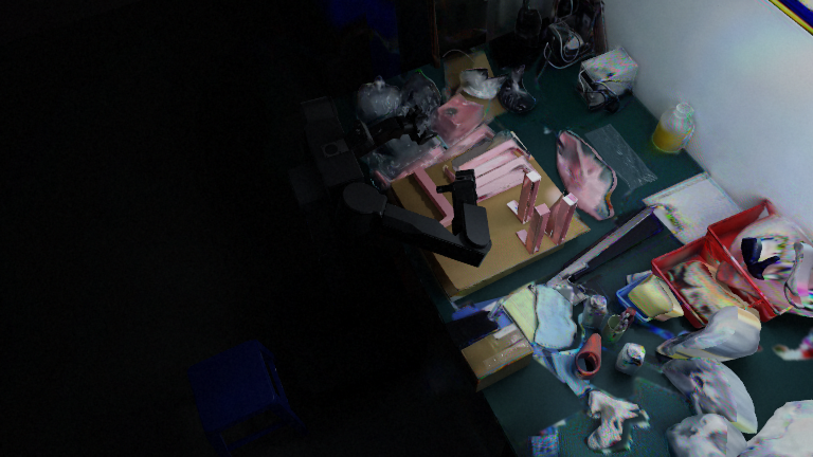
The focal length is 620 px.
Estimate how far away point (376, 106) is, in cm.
274.9
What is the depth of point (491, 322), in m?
2.235
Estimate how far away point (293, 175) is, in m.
1.993
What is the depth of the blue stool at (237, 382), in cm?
272.7
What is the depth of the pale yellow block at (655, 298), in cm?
213.7
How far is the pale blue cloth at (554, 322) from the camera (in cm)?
235.8
